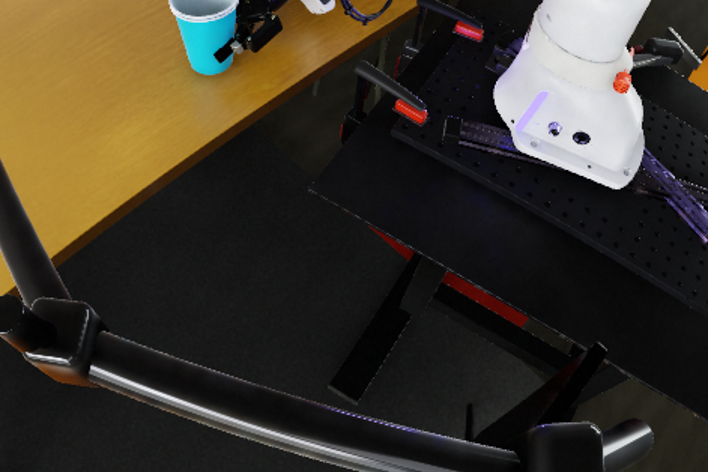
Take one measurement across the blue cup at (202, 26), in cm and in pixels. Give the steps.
True size ≈ 7.7 cm
Edge pixels: (179, 26), (234, 26)
Apparent size = 234 − 179 = 55 px
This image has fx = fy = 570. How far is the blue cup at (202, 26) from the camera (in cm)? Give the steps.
Depth = focal length × true size / apparent size = 570 × 7.7 / 55 = 79.8 cm
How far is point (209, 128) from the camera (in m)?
0.771
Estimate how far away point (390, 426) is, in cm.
22.5
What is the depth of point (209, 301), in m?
1.413
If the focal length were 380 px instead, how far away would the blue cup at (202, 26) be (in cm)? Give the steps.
Depth = focal length × true size / apparent size = 380 × 7.7 / 55 = 53.2 cm
